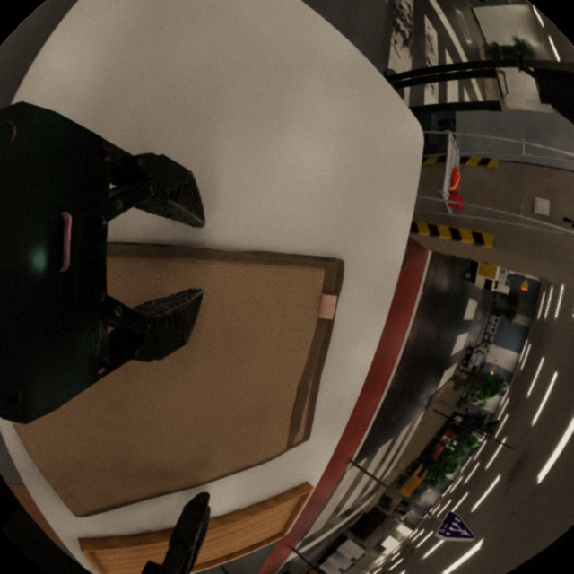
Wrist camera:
Between the wooden tray wall at [266, 506] and the spot at [110, 110], the one more in the foreground is the spot at [110, 110].
The spot at [379, 279] and the rack at [451, 156] are 167 cm apart.
The distance from the camera to the rack at [451, 156] is 140 cm.
The spot at [300, 18] has a depth from the camera of 20 cm.
Between the spot at [81, 172] and the spot at [260, 231], the one more in the foreground is the spot at [81, 172].
The spot at [260, 231] and the spot at [110, 110] are 19 cm apart.
